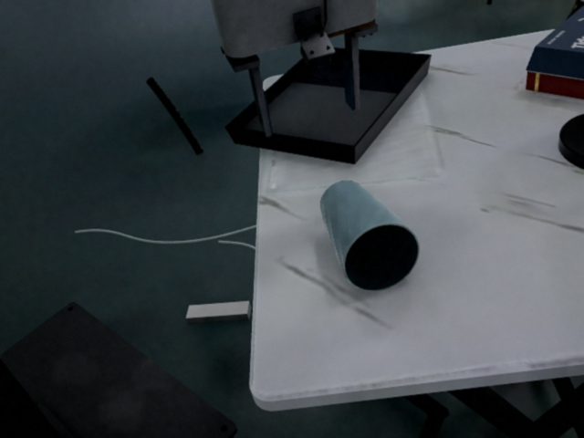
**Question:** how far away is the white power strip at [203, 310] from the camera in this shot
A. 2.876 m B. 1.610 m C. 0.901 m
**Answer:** B

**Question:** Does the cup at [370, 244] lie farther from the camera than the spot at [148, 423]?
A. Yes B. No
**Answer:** B

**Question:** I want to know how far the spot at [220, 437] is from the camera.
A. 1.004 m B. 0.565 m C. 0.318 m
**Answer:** A

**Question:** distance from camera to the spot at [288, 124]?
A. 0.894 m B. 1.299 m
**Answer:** A

